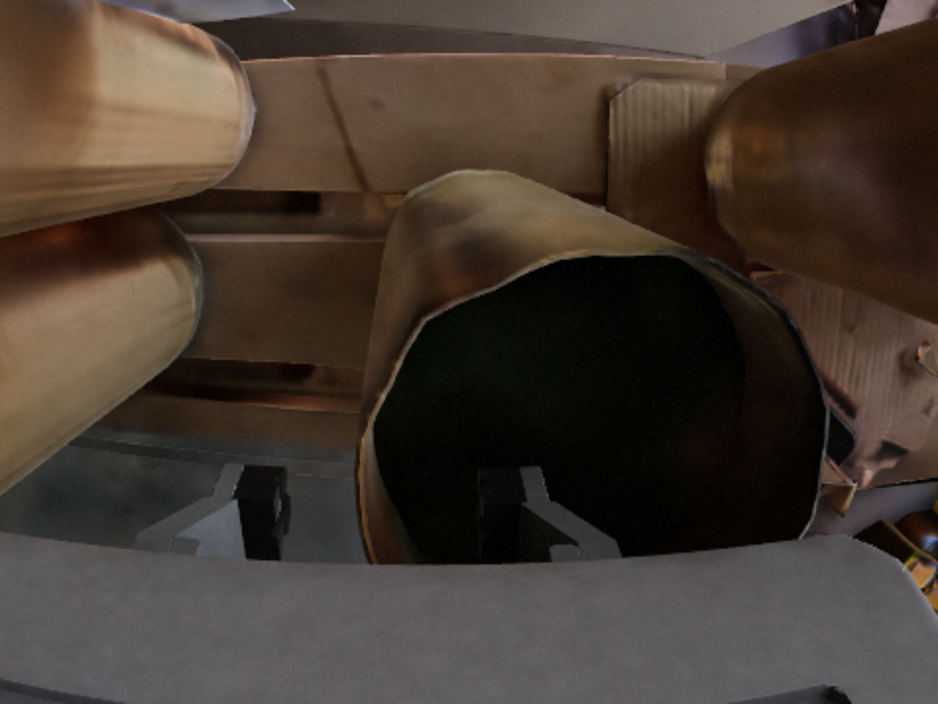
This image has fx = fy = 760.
Looking at the image, how far left or right of the fingertips is the spot at [154, 233]? (in cm) Positive means right.
Answer:
-15.9
right shift needed to reach the spot at [451, 467]?
Answer:
yep
The spot at [451, 467]: still ahead of the fingertips after they advance 2.1 centimetres in the direction they face?
Answer:
yep
if the hand moves 40 centimetres straight ahead, does it still fall short of the spot at [154, 233]
Answer:
nope
